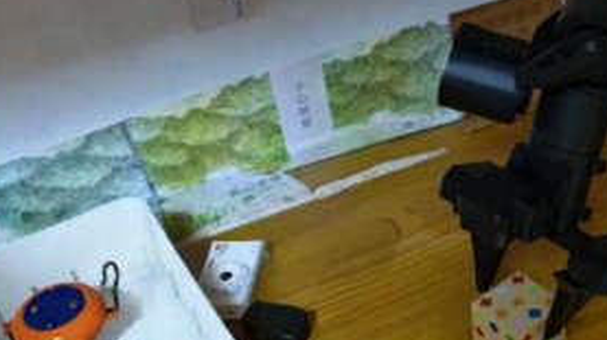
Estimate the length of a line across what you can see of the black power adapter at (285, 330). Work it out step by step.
Physical size ~ 6.4 cm
Endpoints: (241, 325), (311, 334)
Size in pixels = sqrt((311 - 241)**2 + (334 - 325)**2) = 71 px
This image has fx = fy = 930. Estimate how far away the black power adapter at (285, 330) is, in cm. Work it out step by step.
Depth = focal length * physical size / size in pixels = 930 * 6.4 / 71 = 83.8 cm
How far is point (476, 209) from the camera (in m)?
0.68
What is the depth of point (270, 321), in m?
0.84
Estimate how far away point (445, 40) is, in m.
1.08
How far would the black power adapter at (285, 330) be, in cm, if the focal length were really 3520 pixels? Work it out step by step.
Depth = focal length * physical size / size in pixels = 3520 * 6.4 / 71 = 317.3 cm
